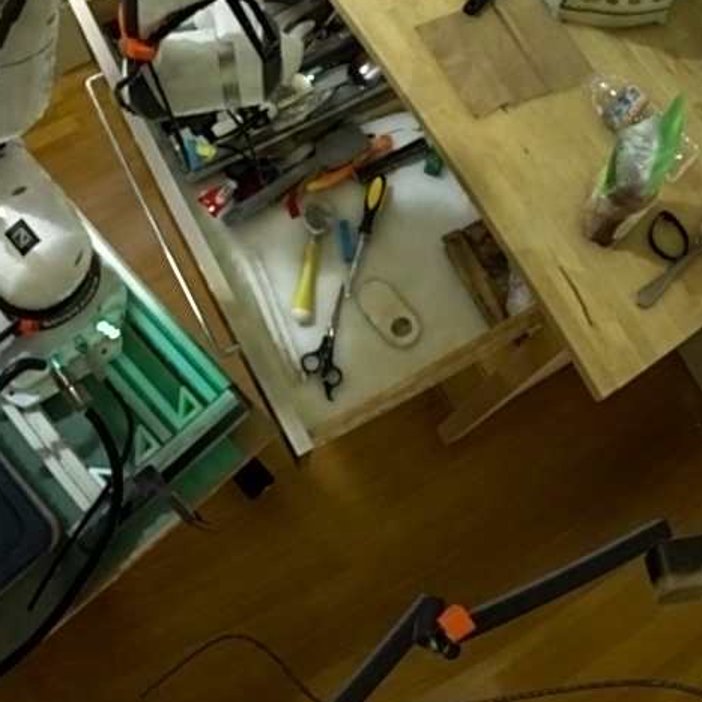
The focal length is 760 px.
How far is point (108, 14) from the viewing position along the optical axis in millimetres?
1110

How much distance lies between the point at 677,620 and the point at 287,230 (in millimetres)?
1352

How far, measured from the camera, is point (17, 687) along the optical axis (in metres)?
1.510

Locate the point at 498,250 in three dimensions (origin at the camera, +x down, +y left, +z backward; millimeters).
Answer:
(-142, -214, -1080)

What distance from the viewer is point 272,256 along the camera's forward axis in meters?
1.069

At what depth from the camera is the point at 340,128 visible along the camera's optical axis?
1123mm

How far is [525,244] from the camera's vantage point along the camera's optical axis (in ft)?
2.933

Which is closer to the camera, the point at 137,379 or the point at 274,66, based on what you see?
the point at 274,66

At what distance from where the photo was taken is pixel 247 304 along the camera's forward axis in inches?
41.25

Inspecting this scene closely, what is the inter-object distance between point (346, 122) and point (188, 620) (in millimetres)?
1114

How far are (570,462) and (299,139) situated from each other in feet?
3.450

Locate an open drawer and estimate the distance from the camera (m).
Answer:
(391, 379), 1.036 m

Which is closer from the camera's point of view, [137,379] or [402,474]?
[137,379]

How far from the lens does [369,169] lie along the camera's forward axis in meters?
1.089

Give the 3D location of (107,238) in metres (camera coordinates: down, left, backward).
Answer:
(-0.274, 0.604, -1.801)

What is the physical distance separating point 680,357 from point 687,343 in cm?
6.2

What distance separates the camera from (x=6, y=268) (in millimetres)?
563
